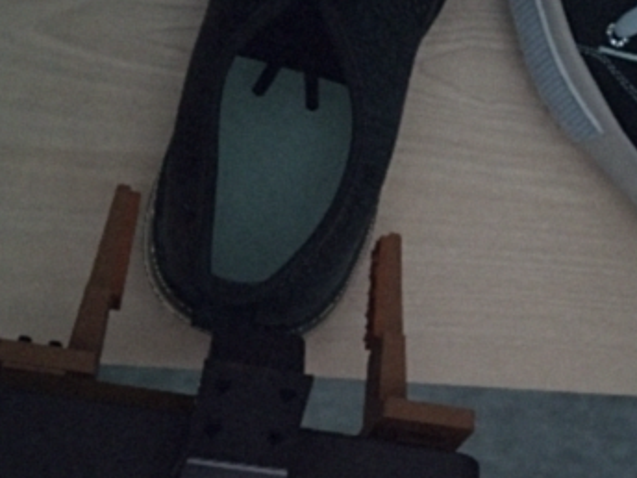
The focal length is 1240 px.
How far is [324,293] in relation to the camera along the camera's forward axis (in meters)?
0.44

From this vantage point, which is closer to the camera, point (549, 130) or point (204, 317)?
point (204, 317)

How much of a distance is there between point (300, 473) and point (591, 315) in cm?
20.9

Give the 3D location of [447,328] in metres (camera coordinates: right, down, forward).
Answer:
(0.051, 0.036, 0.493)

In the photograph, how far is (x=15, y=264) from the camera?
0.47 m

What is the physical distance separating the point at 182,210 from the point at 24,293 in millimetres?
99

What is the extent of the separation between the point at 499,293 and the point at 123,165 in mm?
156

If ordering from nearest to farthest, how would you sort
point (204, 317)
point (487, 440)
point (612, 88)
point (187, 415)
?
point (187, 415), point (204, 317), point (612, 88), point (487, 440)

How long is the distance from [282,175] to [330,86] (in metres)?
0.04

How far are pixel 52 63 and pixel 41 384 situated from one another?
7.11 inches

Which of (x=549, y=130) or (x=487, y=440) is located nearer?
(x=549, y=130)

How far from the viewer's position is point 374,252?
1.284ft

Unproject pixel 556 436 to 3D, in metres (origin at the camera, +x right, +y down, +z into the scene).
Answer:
(0.254, 0.211, 1.306)

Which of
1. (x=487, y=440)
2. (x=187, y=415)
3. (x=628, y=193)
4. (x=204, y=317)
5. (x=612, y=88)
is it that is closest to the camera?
(x=187, y=415)

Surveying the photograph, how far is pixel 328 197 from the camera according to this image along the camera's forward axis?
0.45 metres

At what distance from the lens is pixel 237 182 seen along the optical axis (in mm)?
448

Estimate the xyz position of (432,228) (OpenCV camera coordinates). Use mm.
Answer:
(46, -4, 494)

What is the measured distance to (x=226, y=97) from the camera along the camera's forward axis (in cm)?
45.0

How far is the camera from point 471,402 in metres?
1.30

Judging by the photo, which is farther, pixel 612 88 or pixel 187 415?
pixel 612 88

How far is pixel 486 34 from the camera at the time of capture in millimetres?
499

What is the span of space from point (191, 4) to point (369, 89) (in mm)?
112

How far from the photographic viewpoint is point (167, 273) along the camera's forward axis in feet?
1.45
